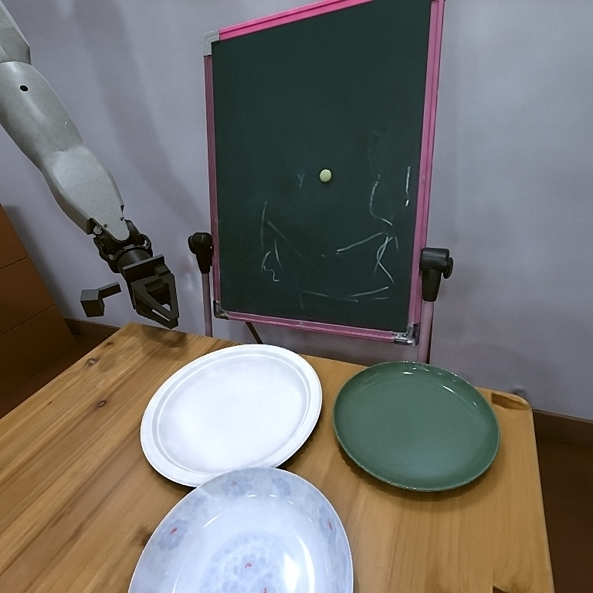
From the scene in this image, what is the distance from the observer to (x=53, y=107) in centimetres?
60.6

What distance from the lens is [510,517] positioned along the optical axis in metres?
0.329

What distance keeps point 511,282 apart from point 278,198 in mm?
635

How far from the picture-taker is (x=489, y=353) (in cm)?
105.9

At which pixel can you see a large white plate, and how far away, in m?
(214, 430), 0.454 m

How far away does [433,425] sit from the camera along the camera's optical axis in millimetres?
413

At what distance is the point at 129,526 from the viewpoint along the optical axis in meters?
0.364

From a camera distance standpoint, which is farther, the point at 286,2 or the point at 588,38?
the point at 286,2

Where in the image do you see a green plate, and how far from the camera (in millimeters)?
(442, 442), 393 millimeters

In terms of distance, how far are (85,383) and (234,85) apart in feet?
2.301

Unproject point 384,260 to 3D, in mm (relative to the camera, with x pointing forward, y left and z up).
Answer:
(745, -184, 75)

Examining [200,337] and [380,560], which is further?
[200,337]

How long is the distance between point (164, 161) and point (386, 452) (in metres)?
1.113

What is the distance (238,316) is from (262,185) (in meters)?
0.333

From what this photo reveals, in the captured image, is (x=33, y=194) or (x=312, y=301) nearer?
(x=312, y=301)

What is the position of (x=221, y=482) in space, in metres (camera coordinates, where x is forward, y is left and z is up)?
(0.362, 0.075, -0.188)

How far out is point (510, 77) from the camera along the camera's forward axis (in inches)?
28.41

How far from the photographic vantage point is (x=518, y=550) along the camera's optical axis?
0.307 metres

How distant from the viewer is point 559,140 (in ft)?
2.435
